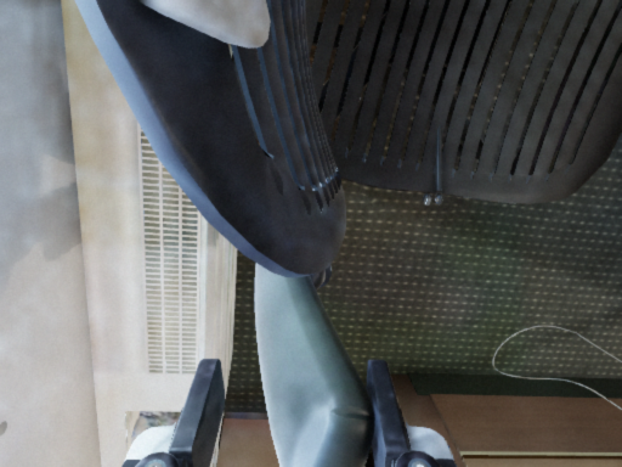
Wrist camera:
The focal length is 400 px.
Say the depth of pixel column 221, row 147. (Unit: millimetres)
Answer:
Roughly 110 millimetres
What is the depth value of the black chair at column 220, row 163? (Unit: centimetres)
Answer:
Roughly 10.8 centimetres
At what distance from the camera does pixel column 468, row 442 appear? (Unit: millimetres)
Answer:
Roughly 958 millimetres
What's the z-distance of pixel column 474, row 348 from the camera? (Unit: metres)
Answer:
Roughly 1.186 metres
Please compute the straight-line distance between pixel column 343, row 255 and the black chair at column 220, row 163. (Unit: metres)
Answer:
Roughly 0.948 metres
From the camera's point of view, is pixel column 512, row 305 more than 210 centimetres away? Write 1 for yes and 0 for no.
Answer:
0
